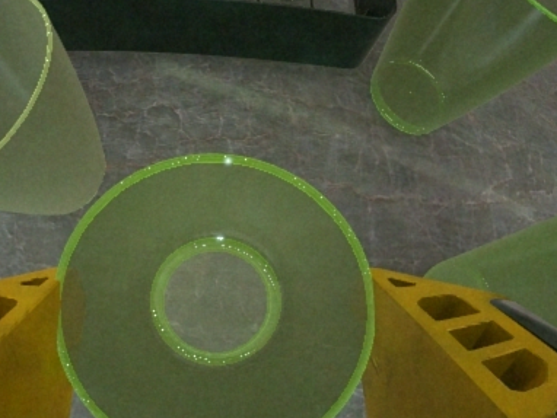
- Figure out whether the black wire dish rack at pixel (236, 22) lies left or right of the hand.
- The black wire dish rack at pixel (236, 22)? right.
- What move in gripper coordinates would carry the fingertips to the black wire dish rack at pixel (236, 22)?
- It's 10 millimeters right, 49 millimeters up and 127 millimeters forward in the gripper's frame.
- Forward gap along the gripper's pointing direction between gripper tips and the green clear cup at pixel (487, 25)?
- 59 millimeters along the approach axis.
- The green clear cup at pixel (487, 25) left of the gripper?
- No
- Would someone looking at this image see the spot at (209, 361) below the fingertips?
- Yes.
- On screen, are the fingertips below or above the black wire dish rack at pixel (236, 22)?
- In the image, the fingertips are below the black wire dish rack at pixel (236, 22).
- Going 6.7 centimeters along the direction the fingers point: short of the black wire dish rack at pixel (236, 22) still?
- Yes
